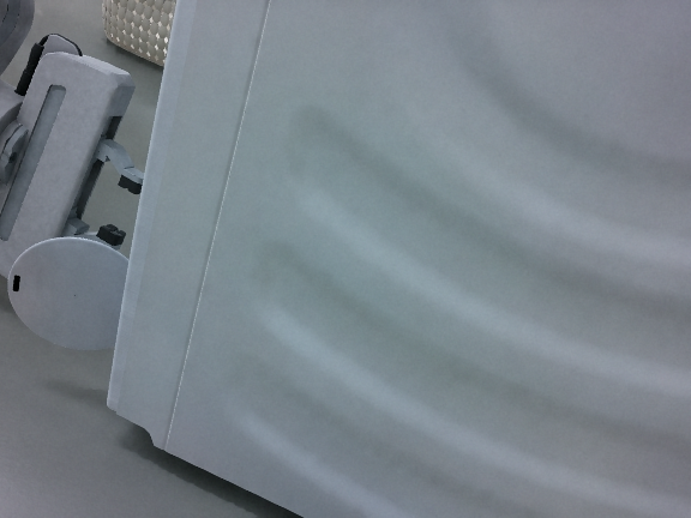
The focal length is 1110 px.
pixel (628,423) depth: 27 in
pixel (535,437) to pixel (155,43) dist: 34 in
pixel (535,437) distance from viewpoint: 29 in
pixel (329,373) camera range: 30 in
camera-to-pixel (7,70) distance: 52 in
which nearer pixel (155,43) or pixel (550,127): pixel (550,127)
sensor-to-pixel (47,271) distance: 33 in
